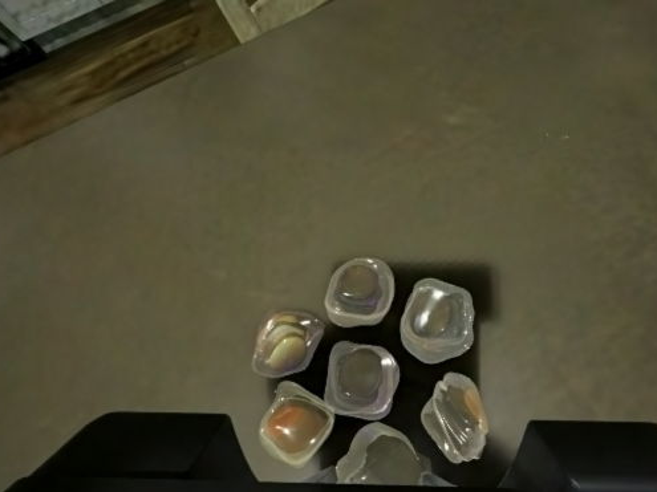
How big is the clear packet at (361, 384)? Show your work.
True size ≈ 4.1 cm
Opposite edges: (356, 417), (368, 345)
Apparent size = √((368 − 356)² + (417 − 345)²) = 73 px
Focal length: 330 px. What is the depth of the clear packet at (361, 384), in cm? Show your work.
Distance = focal length × true size / apparent size = 330 × 4.1 / 73 = 18.5 cm
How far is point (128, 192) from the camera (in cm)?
27.1
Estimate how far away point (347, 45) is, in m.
0.290
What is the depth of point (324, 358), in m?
0.214
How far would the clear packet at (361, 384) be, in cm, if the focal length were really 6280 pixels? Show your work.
Distance = focal length × true size / apparent size = 6280 × 4.1 / 73 = 352.7 cm
